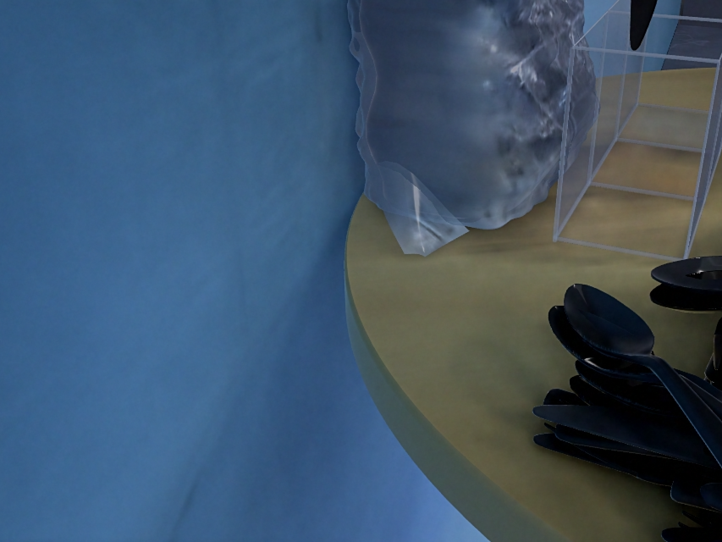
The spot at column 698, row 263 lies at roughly thirty-seven centimetres from the camera.
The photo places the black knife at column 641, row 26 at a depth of forty-one centimetres.
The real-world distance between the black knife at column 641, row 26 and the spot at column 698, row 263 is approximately twelve centimetres.
